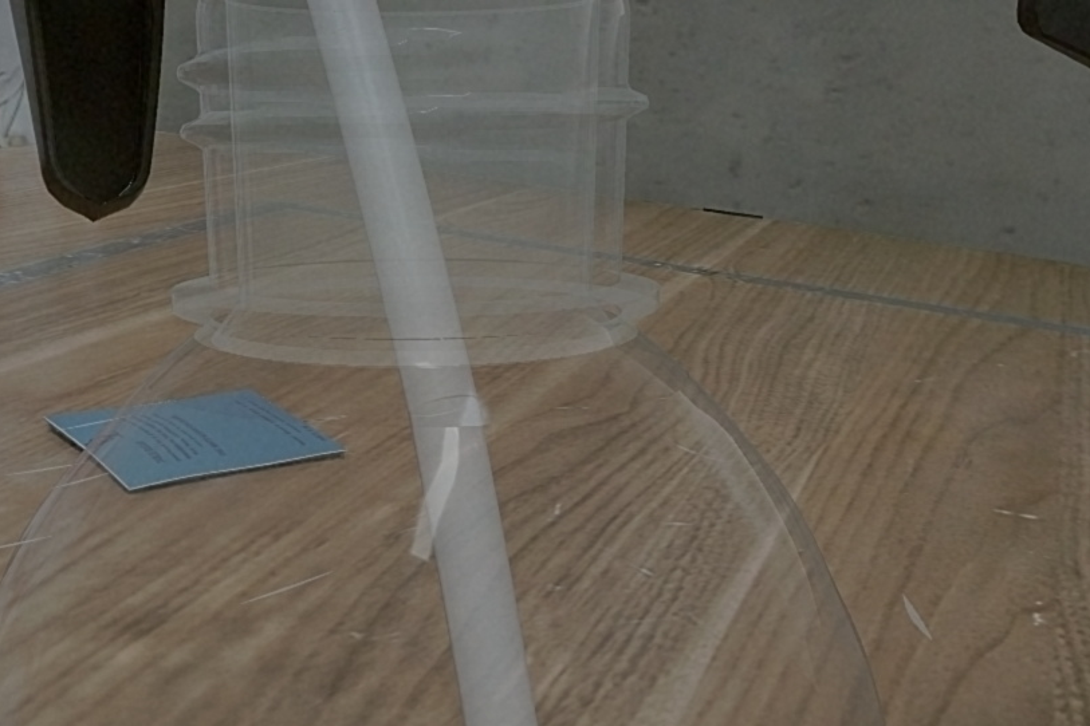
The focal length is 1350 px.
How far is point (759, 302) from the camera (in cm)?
70.9
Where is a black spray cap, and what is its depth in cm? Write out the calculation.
Position in the image: (89, 102)
Edge pixels: (29, 111), (156, 111)
Size in the image = 156 - 29 = 127 px
Actual size ≈ 1.2 cm
Depth = focal length * actual size / size in the image = 1350 * 1.2 / 127 = 12.8 cm
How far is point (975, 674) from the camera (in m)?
0.335
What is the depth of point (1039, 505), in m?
0.453
